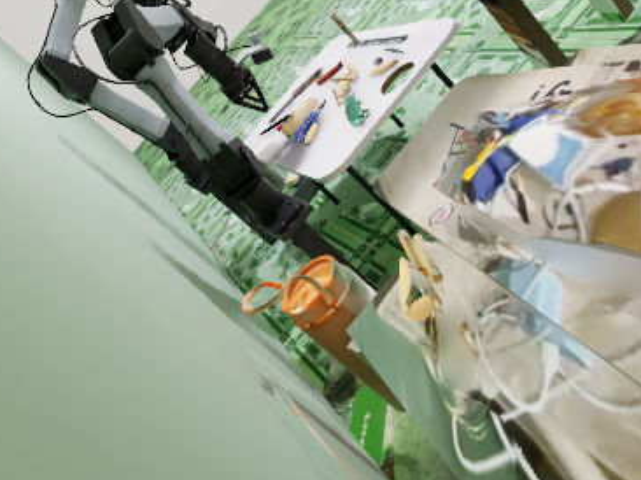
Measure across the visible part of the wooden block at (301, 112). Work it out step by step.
Physical span ~ 10.4 cm
Edge pixels: (284, 134), (314, 98)
Span in the image = sqrt((314 - 284)**2 + (134 - 98)**2) = 47 px
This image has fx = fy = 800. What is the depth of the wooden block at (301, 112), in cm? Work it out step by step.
Depth = focal length * physical span / span in the image = 800 * 10.4 / 47 = 177.0 cm
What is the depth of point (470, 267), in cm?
100.0
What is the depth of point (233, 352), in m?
1.09
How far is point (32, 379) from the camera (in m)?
0.45
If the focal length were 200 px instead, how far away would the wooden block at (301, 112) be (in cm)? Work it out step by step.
Depth = focal length * physical span / span in the image = 200 * 10.4 / 47 = 44.3 cm
